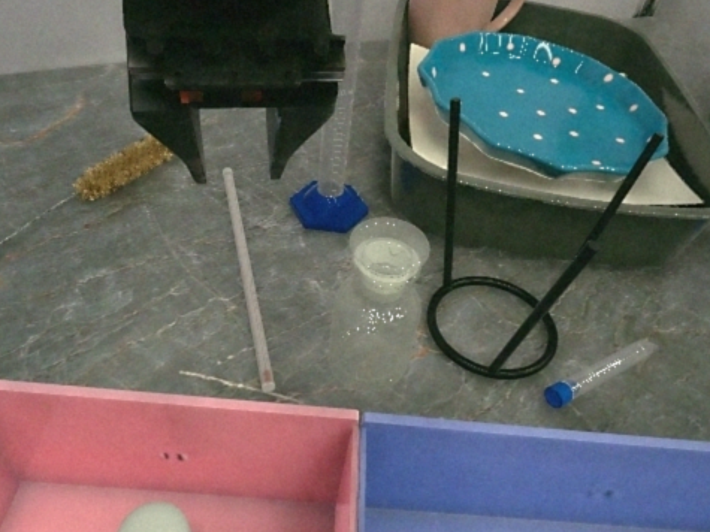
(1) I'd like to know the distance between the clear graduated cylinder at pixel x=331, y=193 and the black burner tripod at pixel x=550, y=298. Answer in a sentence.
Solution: The estimated distance from the black burner tripod at pixel x=550, y=298 to the clear graduated cylinder at pixel x=331, y=193 is 197 mm.
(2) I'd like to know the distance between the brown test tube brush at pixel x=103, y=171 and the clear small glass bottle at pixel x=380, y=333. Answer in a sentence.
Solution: The estimated distance from the clear small glass bottle at pixel x=380, y=333 to the brown test tube brush at pixel x=103, y=171 is 250 mm.
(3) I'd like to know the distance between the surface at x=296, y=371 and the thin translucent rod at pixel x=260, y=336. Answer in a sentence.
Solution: The estimated distance from the thin translucent rod at pixel x=260, y=336 to the surface at x=296, y=371 is 29 mm.
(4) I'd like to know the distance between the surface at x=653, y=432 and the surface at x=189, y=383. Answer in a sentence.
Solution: The estimated distance from the surface at x=189, y=383 to the surface at x=653, y=432 is 258 mm.
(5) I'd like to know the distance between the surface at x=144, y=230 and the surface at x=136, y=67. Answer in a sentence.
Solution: The estimated distance from the surface at x=136, y=67 to the surface at x=144, y=230 is 198 mm.
